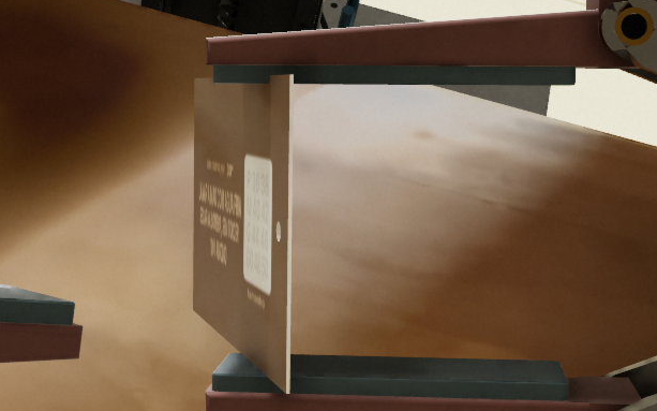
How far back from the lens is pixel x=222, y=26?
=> 110.8 cm.
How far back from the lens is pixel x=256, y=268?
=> 24.3 cm.
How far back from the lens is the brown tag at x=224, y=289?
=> 27.1 cm.
